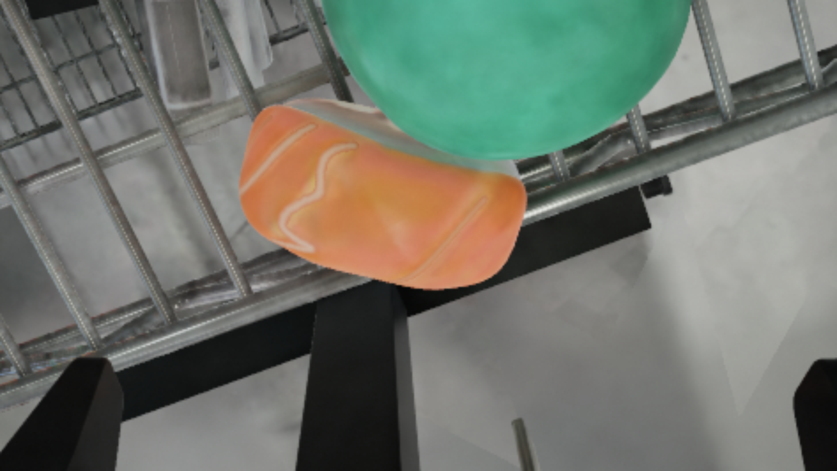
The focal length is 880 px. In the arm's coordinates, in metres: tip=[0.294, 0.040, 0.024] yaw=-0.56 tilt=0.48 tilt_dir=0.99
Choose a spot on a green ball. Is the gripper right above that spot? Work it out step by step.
Green ball: at (448, 38)
Going straight down, the gripper lands at: (430, 208)
Gap right in the picture: about 0.000 m
Gap up in the picture: about 0.037 m
Picture right, in the arm's axes = (cos(yaw), sin(yaw)) = (cos(-0.56), sin(-0.56)) = (0.847, -0.531)
Picture up, in the arm's axes = (-sin(yaw), cos(yaw)) = (0.531, 0.847)
Move = gap right * picture right + gap up * picture up = 0.000 * (0.847, -0.531) + 0.037 * (0.531, 0.847) = (0.020, 0.031) m
New position = tip + move = (0.294, 0.040) + (0.020, 0.031) = (0.314, 0.071) m
Length of the move = sqrt(0.020^2 + 0.031^2) = 0.037 m
Lined up (within 0.02 m)? 0.037 >= 0.02, so no
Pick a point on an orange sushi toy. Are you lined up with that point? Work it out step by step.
Orange sushi toy: at (317, 170)
Going straight down, the gripper lands at: (430, 208)
Gap right in the picture: about -0.022 m
Gap up in the picture: about 0.006 m
Picture right, in the arm's axes = (cos(yaw), sin(yaw)) = (cos(-0.56), sin(-0.56)) = (0.847, -0.531)
Picture up, in the arm's axes = (-sin(yaw), cos(yaw)) = (0.531, 0.847)
Move = gap right * picture right + gap up * picture up = -0.022 * (0.847, -0.531) + 0.006 * (0.531, 0.847) = (-0.015, 0.017) m
New position = tip + move = (0.294, 0.040) + (-0.015, 0.017) = (0.279, 0.057) m
Length of the move = sqrt((-0.015)^2 + 0.017^2) = 0.023 m
Lined up (within 0.02 m)? 0.023 >= 0.02, so no
